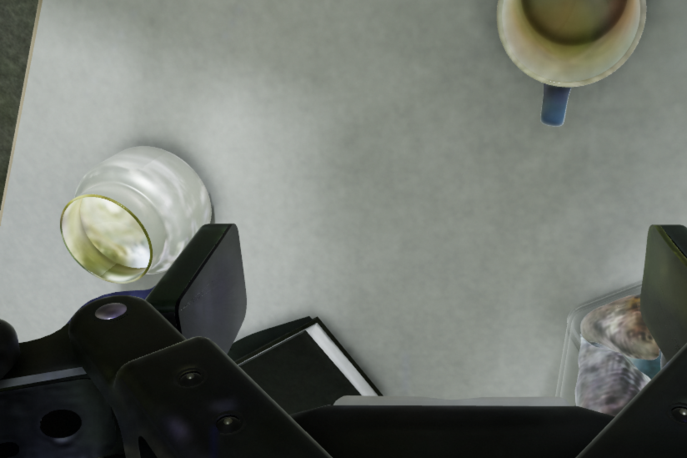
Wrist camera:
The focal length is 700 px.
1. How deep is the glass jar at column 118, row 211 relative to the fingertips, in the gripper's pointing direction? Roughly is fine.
About 24 cm, forward only.
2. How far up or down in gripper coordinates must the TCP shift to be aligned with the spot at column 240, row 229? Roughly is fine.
Shift 11 cm down.
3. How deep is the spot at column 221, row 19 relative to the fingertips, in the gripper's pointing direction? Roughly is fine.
About 26 cm, forward only.
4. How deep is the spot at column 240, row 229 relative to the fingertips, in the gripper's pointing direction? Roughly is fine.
About 28 cm, forward only.
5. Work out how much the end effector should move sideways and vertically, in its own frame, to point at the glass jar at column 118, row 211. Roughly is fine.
You'd move 19 cm left and 9 cm down.
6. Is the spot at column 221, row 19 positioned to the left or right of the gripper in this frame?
left
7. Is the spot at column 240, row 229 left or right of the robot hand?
That's left.
